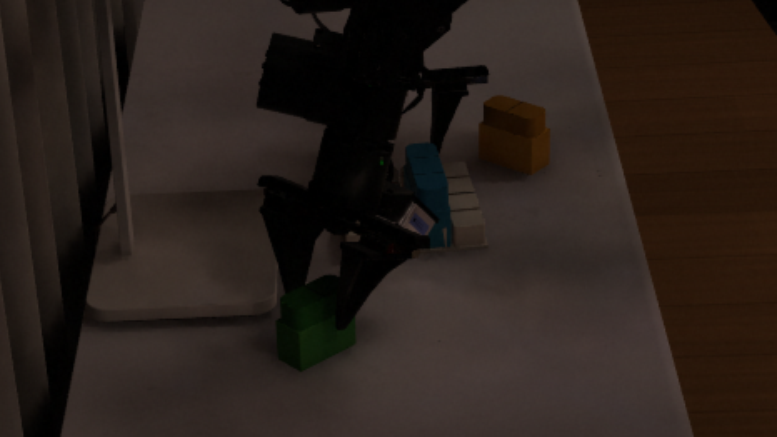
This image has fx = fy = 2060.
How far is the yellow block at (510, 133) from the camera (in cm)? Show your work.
True size: about 7.0 cm
Opposite edges: (478, 124), (549, 145)
Size in the image = sqrt((549 - 478)^2 + (145 - 124)^2) = 74 px
Depth = focal length * true size / size in the image = 2060 * 7.0 / 74 = 194.9 cm
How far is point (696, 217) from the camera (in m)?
3.360
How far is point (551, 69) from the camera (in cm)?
212.8
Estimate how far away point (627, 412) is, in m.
1.591
